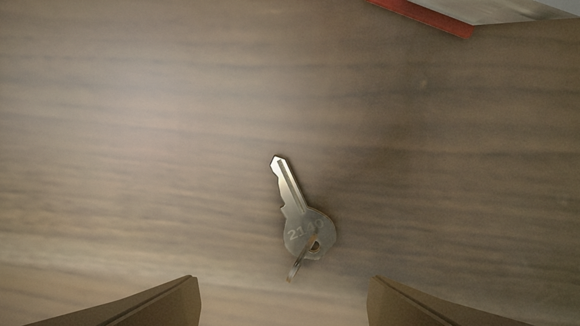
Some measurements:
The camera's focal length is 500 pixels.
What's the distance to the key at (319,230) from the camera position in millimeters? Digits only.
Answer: 174
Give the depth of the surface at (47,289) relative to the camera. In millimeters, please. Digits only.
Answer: 186
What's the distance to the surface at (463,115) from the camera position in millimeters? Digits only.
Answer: 165
